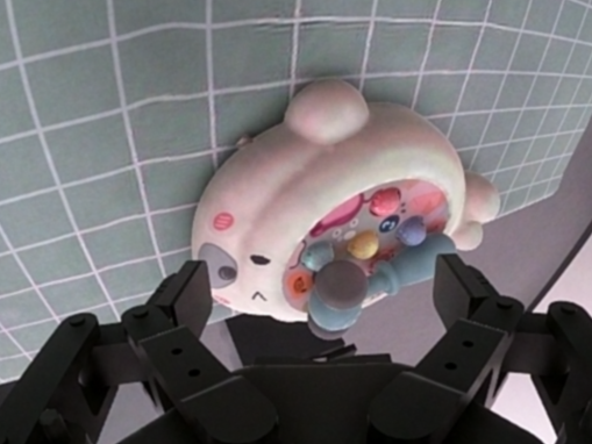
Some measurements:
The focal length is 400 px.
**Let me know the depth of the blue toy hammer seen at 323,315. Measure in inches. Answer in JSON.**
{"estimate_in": 10.1}

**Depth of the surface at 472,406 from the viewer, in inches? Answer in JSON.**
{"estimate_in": 2.6}

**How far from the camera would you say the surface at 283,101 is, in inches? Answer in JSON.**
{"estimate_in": 9.0}

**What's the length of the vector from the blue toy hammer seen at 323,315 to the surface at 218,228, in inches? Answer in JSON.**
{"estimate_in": 3.4}

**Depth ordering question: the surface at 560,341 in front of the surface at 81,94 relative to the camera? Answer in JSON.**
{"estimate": true}

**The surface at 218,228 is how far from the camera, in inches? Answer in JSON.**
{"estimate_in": 9.5}

